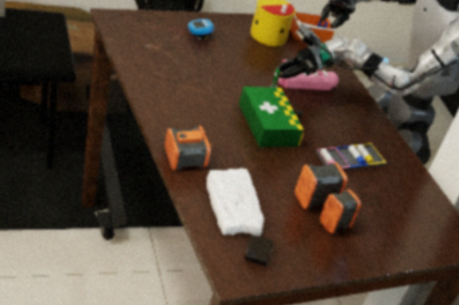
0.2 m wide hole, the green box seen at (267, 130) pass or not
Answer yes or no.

Yes

